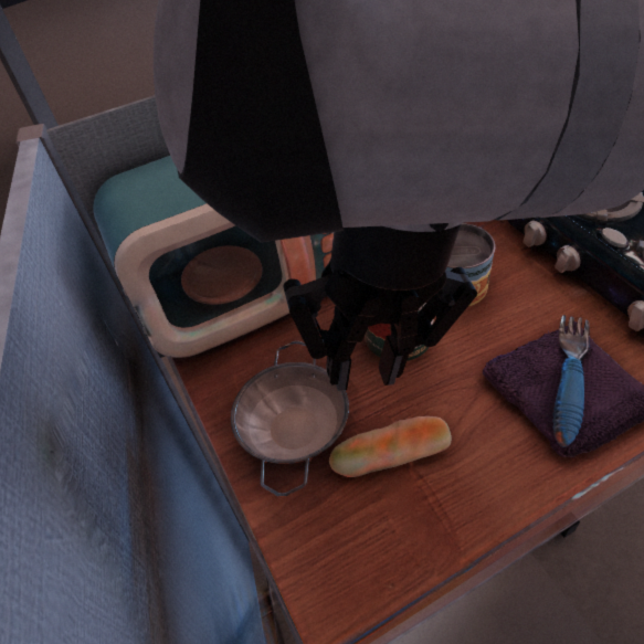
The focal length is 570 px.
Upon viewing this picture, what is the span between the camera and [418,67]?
0.15 meters

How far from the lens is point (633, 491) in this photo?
1147 mm

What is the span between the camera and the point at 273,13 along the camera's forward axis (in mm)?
129

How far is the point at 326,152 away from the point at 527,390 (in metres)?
0.38

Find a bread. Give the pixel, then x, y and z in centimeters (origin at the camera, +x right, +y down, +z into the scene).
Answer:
[430,433], at (8.6, 8.8, 44.8)

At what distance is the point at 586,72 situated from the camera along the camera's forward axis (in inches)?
6.18

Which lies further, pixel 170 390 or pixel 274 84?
pixel 170 390

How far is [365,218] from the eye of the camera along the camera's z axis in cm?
18.2

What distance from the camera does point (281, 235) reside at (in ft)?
0.60

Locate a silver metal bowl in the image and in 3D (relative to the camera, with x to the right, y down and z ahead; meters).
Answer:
[273,424], at (-0.042, 0.090, 0.495)

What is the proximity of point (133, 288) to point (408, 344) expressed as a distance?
0.757 feet

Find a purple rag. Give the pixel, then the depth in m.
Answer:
(520, 382), 0.482 m

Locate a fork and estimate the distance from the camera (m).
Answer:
[573, 379], 0.461 m

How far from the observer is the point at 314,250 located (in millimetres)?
542

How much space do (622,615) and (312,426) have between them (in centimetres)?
86.4

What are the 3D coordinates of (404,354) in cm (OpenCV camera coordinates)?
(6.2, 2.4, 42.3)

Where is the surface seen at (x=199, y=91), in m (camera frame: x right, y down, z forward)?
(-0.031, -0.059, 0.147)

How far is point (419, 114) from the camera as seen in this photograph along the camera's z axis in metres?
0.15

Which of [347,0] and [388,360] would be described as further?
[388,360]

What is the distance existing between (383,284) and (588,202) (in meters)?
0.15

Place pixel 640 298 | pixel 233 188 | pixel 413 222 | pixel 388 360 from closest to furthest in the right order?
pixel 233 188
pixel 413 222
pixel 388 360
pixel 640 298
